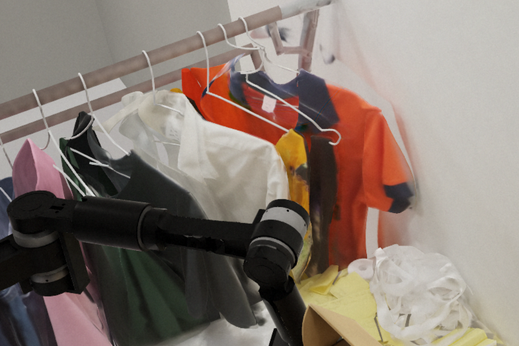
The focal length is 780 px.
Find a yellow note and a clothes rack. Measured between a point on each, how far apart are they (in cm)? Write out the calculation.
Yellow note: pixel (344, 286), depth ≈ 150.5 cm
Clothes rack: pixel (307, 8), depth ≈ 143.9 cm
Gap across the image ≈ 52.8 cm
Depth gap = 150.5 - 143.9 = 6.6 cm
Distance = √(gap across the image² + depth gap²) = √(52.8² + 6.6²) = 53.2 cm
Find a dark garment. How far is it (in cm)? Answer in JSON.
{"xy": [330, 170], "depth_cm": 143.9}
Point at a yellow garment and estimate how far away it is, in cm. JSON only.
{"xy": [292, 145], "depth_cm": 137.6}
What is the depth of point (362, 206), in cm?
149.2
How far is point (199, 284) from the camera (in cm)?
134.9
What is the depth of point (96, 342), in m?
1.326
